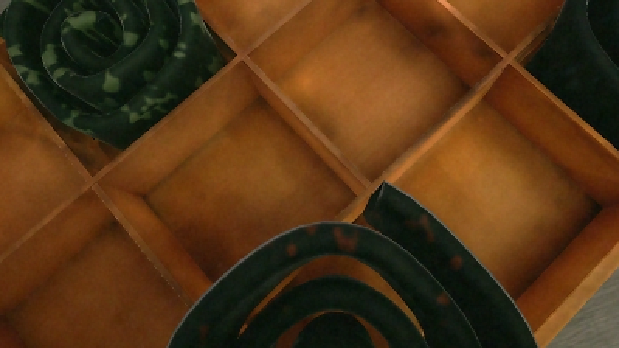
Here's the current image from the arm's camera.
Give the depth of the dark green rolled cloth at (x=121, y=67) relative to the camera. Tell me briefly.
Close to 19.0 centimetres.

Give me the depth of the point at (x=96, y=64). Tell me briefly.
Estimated at 20.1 centimetres.

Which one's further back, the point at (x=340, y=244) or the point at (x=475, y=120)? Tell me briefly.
Farther: the point at (x=475, y=120)

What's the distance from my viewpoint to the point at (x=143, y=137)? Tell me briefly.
Somewhere near 20.2 centimetres.

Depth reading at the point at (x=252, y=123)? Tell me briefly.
Roughly 24.4 centimetres.

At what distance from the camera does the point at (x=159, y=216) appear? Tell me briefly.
Somewhere near 23.9 centimetres.

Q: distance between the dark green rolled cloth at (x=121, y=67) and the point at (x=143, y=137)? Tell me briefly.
Approximately 3.1 centimetres.

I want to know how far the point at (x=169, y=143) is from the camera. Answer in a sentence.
The camera is 21.9 centimetres from the point at (x=169, y=143).

